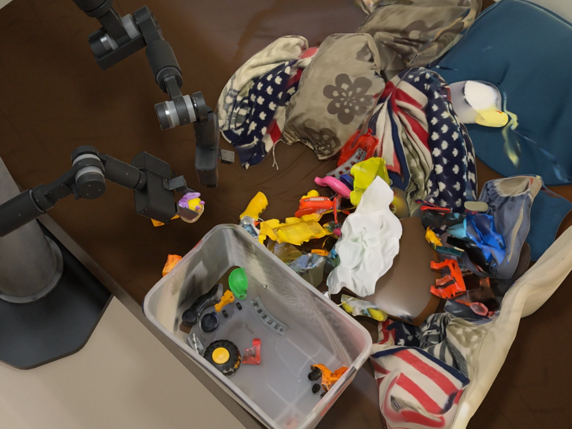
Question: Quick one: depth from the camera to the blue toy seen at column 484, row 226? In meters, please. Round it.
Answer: ~2.2 m

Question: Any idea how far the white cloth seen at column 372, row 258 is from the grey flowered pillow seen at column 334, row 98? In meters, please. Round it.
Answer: ~0.4 m

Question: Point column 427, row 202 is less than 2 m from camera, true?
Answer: nope

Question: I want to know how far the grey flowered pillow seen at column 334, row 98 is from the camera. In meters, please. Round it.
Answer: ~2.4 m

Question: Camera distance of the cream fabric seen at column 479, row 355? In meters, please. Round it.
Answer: ~2.1 m

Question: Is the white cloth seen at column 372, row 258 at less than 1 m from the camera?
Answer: nope

